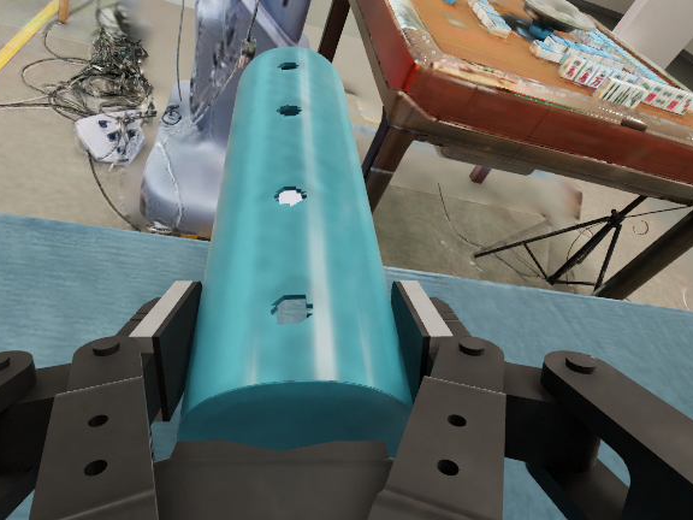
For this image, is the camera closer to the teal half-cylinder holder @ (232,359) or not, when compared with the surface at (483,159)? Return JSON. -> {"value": true}
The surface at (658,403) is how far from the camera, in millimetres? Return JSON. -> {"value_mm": 74}
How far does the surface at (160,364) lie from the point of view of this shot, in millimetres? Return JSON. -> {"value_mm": 93}
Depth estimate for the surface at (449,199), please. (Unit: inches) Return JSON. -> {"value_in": 79.2}
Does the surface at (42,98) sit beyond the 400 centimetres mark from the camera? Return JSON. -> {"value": false}
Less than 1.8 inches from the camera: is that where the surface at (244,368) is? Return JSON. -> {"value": false}
